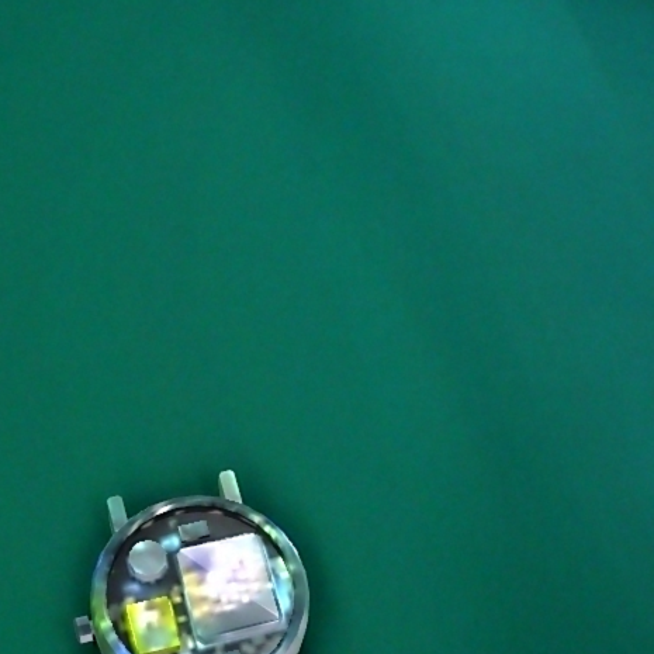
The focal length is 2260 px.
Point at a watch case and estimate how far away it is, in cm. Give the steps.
Pixel: (248, 584)
Edge pixels: (94, 572), (304, 572)
Apparent size = 304 − 94 = 210 px
Physical size ≈ 3.6 cm
Depth = focal length × physical size ÷ apparent size = 2260 × 3.6 ÷ 210 = 38.7 cm
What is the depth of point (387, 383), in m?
0.412
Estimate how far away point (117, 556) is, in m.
0.387
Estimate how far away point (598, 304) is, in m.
0.421
